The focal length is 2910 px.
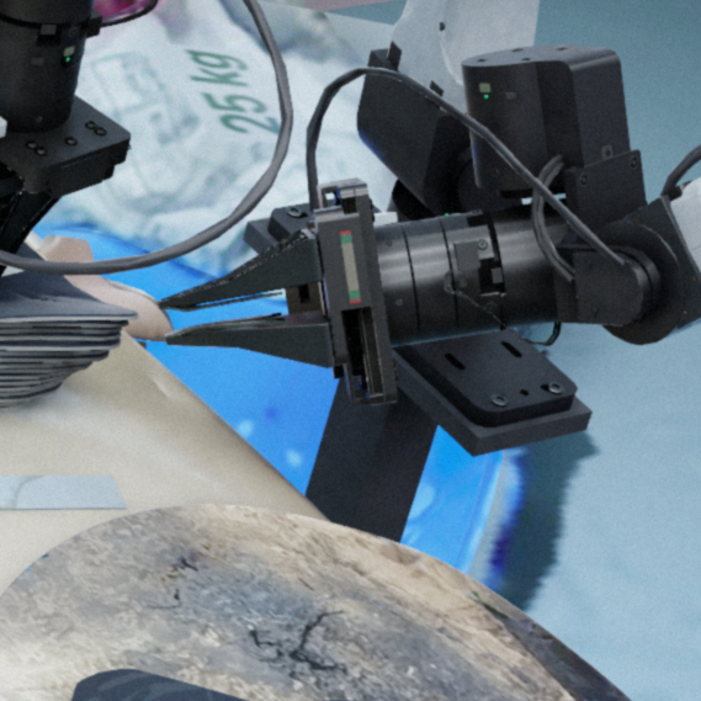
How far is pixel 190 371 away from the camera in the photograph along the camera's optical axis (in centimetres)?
261.0

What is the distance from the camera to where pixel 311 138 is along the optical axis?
1.43 m

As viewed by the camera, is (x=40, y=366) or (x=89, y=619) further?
(x=40, y=366)

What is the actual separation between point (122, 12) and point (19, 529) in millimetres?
1463

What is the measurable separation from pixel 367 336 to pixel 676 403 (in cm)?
161.1

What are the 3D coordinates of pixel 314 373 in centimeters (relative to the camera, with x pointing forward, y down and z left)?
(259.2, 2.1, 3.2)

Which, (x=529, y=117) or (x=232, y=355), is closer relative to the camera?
(x=529, y=117)

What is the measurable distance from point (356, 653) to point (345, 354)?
140 millimetres

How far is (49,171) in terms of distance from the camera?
1297 millimetres

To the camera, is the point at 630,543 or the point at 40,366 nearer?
the point at 40,366

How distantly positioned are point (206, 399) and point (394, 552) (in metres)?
1.27

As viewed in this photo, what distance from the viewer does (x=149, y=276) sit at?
260.6cm

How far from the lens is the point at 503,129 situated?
132.7 centimetres

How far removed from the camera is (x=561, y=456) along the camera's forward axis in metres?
2.78

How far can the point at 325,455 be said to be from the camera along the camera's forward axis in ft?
5.29

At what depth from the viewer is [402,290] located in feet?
4.38

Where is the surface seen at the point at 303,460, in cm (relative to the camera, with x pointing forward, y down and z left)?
(260.2, 9.8, 4.2)

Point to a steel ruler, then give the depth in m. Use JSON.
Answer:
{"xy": [5, 494], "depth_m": 1.340}
